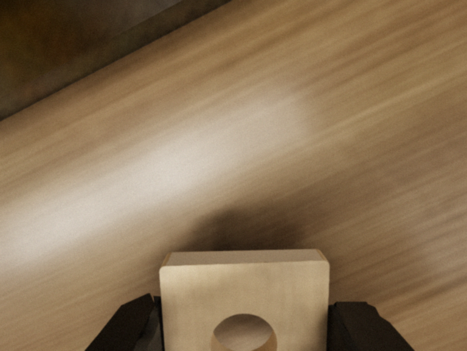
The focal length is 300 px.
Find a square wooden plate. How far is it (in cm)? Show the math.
Position in the image: (197, 284)
Edge pixels: (161, 299), (328, 299)
Size in the image = 328 - 161 = 167 px
True size ≈ 4.3 cm
Depth = focal length · true size / size in the image = 300 · 4.3 / 167 = 7.7 cm
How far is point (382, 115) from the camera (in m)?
0.099
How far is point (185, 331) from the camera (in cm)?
7.9
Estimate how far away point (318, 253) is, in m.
0.080
